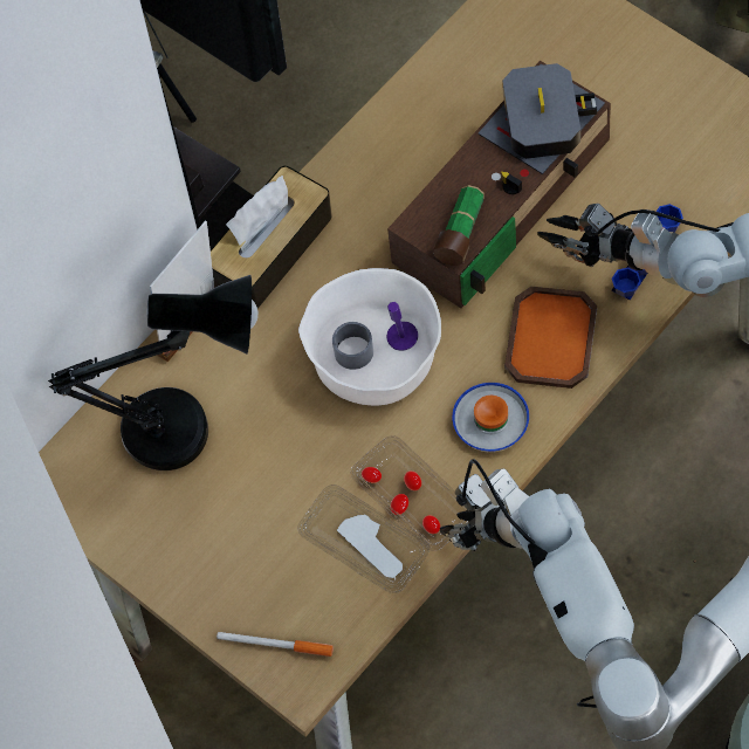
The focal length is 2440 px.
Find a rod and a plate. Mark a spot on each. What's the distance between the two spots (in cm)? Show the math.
Rod: pixel (300, 647), depth ≈ 382.3 cm
Plate: pixel (462, 418), depth ≈ 400.6 cm
Difference across the image ≈ 44.1 cm
Depth difference = 400.6 - 382.3 = 18.3 cm
Total distance = √(difference across the image² + depth difference²) = √(44.1² + 18.3²) = 47.7 cm
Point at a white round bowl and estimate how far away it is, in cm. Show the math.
Position in the image: (370, 303)
Edges: (342, 276), (408, 395)
Span in pixels = √((408 - 342)² + (395 - 276)²) = 136 px
Actual span ≈ 22.8 cm
Depth = focal length × actual span / span in pixels = 2440 × 22.8 / 136 = 409.1 cm
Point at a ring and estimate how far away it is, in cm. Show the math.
Position in the image: (352, 330)
Edges: (352, 322), (352, 369)
Span in pixels = 369 - 322 = 47 px
Actual span ≈ 7.9 cm
Depth = focal length × actual span / span in pixels = 2440 × 7.9 / 47 = 410.1 cm
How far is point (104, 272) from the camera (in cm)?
386.4
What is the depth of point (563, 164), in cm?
412.0
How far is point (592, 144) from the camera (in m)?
4.186
